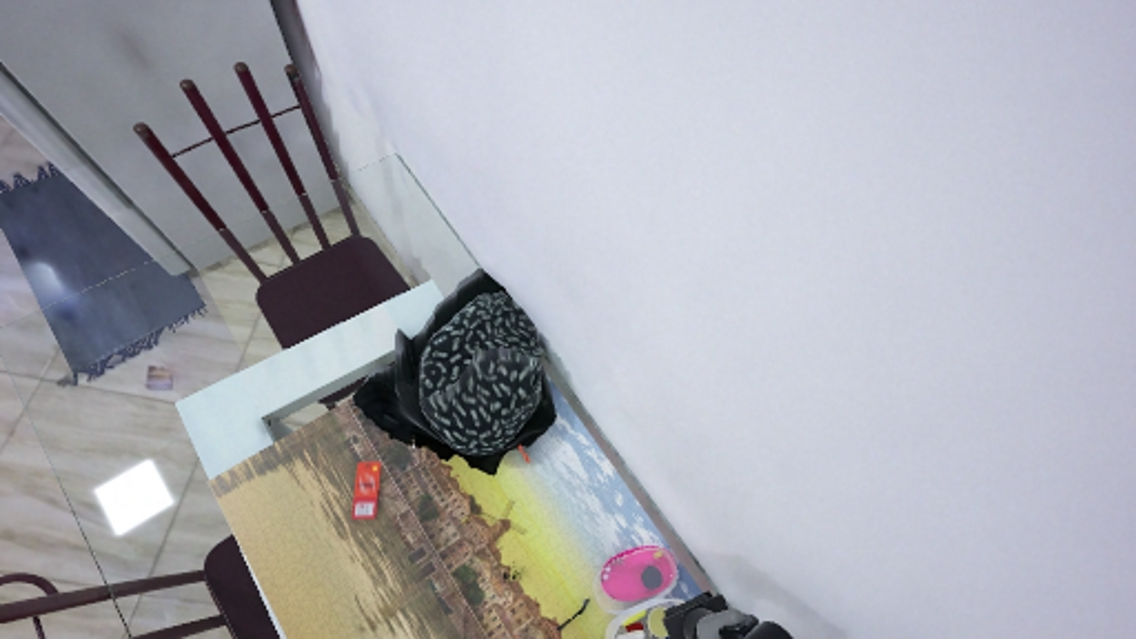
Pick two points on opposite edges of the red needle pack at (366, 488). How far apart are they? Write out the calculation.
Actual size ≈ 9.5 cm
Edges: (363, 519), (369, 461)
Size in the image = sqrt((369 - 363)^2 + (519 - 461)^2) = 58 px
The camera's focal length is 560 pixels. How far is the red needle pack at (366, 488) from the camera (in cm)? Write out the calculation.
Depth = focal length * actual size / size in the image = 560 * 9.5 / 58 = 91.7 cm
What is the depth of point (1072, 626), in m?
0.411
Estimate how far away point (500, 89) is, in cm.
70.5
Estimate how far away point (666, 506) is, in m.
1.007
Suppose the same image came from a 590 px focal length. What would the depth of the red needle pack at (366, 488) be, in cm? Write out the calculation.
Depth = focal length * actual size / size in the image = 590 * 9.5 / 58 = 96.6 cm
